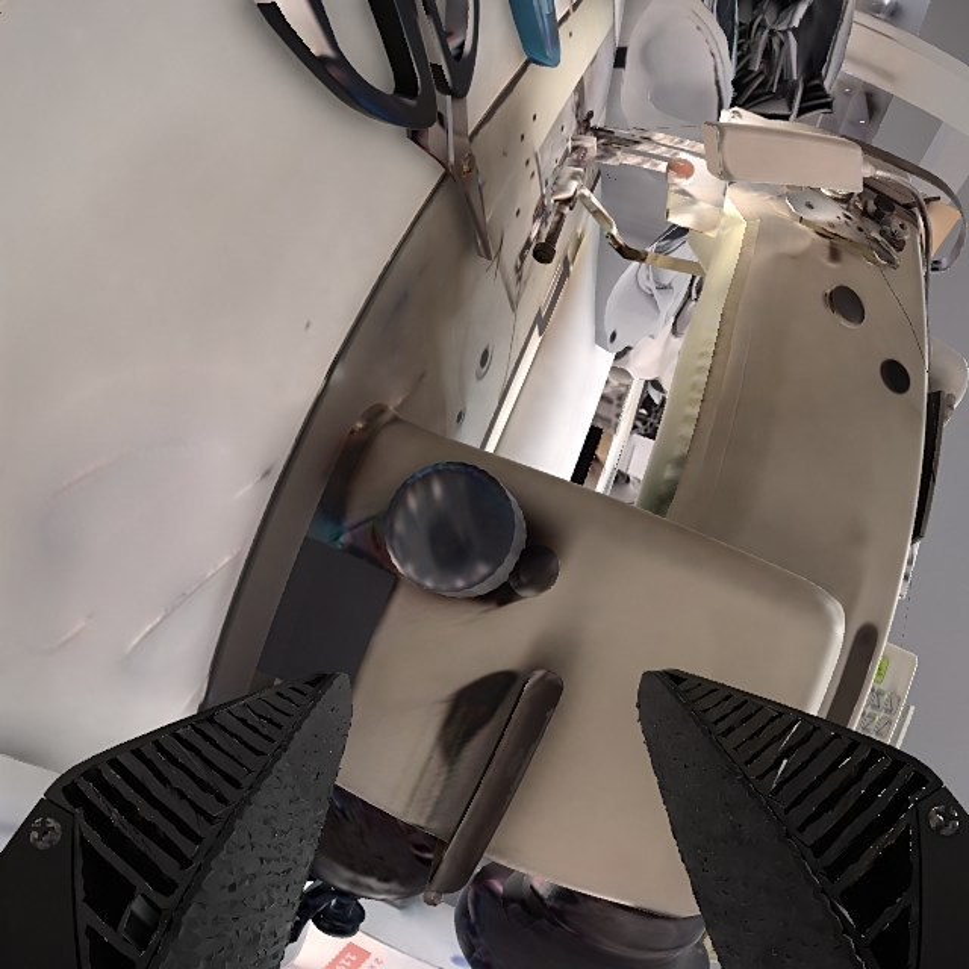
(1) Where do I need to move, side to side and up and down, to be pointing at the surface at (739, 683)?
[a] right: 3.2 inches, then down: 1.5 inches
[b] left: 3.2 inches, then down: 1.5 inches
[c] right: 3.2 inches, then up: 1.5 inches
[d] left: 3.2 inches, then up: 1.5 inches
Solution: [a]
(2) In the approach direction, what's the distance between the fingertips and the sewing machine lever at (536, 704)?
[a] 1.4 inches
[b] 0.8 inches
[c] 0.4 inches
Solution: [a]
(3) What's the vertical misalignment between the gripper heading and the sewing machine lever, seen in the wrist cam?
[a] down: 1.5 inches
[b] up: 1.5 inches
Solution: [a]
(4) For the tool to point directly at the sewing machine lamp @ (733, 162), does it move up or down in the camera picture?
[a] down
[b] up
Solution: [b]
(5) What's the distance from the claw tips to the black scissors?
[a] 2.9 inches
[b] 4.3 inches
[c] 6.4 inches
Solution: [c]
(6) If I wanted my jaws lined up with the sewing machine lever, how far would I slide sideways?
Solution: Right: 0.5 inches
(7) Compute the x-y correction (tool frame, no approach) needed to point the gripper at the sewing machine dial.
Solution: Left: 0.5 inches, then up: 0.4 inches
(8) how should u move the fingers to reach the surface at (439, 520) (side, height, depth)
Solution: Left: 0.6 inches, then up: 0.5 inches, then forward: 2.2 inches
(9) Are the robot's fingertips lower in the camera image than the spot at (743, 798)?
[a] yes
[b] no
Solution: [b]
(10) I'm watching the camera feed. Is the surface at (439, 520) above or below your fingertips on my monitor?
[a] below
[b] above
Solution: [b]
